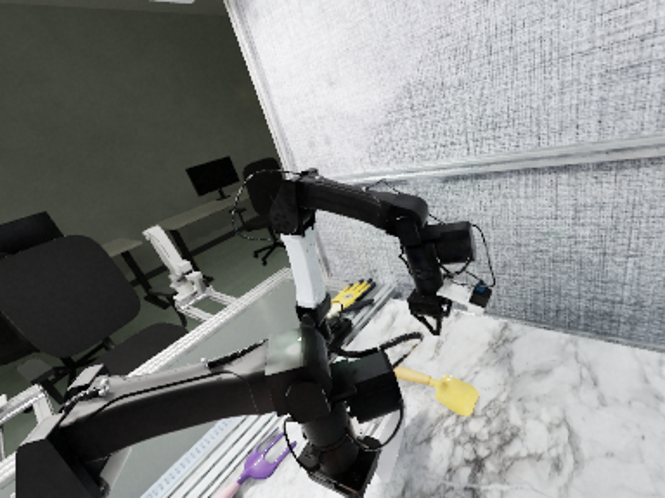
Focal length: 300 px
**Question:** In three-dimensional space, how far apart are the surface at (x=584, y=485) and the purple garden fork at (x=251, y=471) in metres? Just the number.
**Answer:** 0.536

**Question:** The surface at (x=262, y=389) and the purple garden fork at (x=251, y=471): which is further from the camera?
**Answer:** purple garden fork at (x=251, y=471)

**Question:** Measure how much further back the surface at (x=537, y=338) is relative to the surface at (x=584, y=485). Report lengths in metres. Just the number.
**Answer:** 0.239

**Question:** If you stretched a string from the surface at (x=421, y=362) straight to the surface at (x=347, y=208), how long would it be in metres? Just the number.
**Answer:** 0.401

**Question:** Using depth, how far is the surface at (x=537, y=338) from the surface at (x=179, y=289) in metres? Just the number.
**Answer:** 1.280

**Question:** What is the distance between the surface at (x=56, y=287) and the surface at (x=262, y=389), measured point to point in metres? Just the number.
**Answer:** 1.874

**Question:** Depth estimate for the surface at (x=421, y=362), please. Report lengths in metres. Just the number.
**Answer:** 0.681

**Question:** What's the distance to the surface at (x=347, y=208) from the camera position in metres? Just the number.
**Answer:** 0.560

